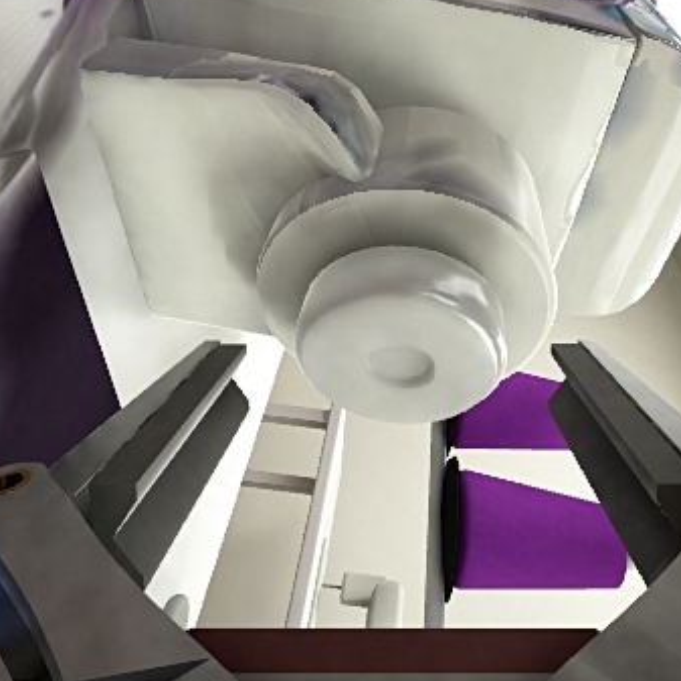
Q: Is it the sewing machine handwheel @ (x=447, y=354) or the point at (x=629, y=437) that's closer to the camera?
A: The point at (x=629, y=437), it seems.
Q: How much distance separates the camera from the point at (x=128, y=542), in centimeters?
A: Around 10.2 centimeters.
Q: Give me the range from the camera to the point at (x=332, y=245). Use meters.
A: Approximately 0.160 meters.
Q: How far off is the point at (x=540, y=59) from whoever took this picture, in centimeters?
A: I'd say 15.2 centimeters.
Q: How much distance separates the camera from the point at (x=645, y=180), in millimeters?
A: It's 182 millimeters away.
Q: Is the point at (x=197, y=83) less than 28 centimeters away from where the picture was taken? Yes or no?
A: yes
